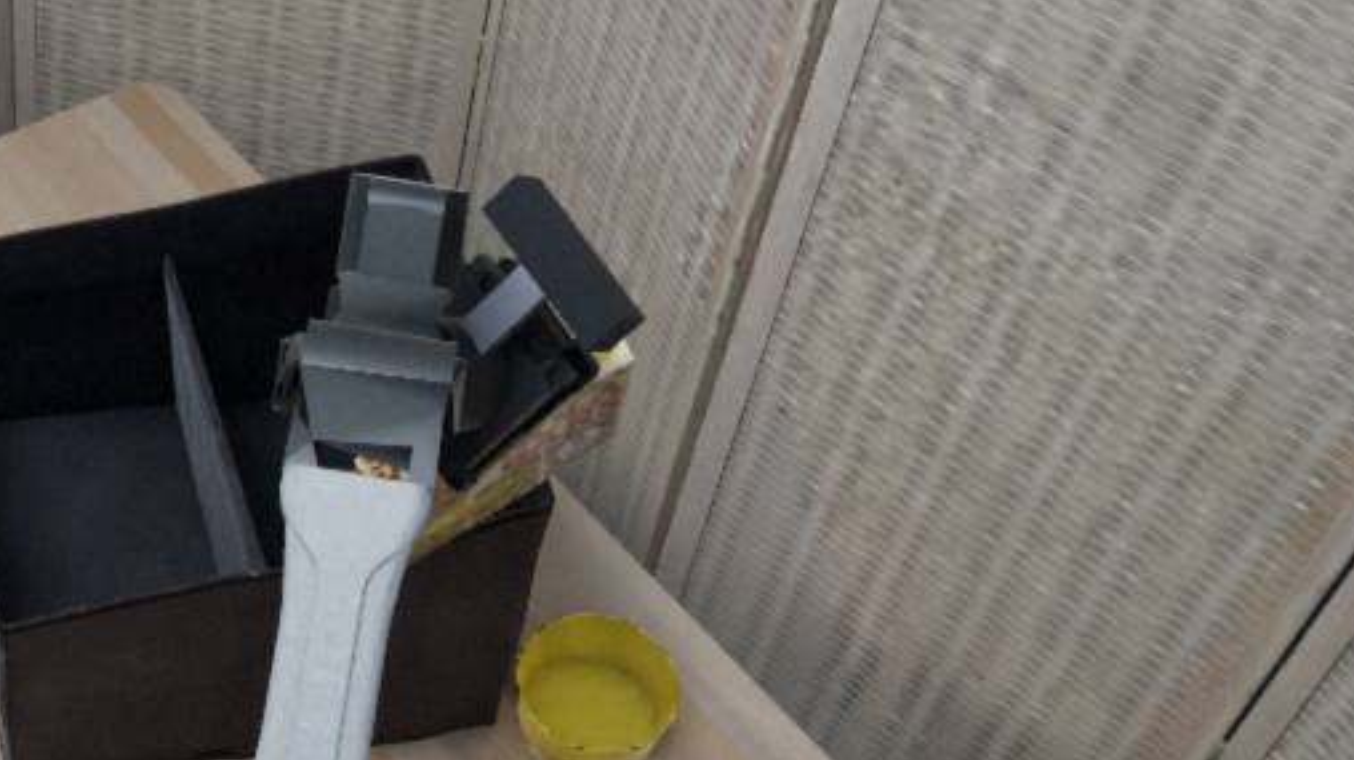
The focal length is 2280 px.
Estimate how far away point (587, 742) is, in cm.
160.2
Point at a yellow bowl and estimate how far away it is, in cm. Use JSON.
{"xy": [574, 686], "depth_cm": 163.3}
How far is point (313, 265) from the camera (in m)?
1.681
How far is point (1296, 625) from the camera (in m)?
1.394
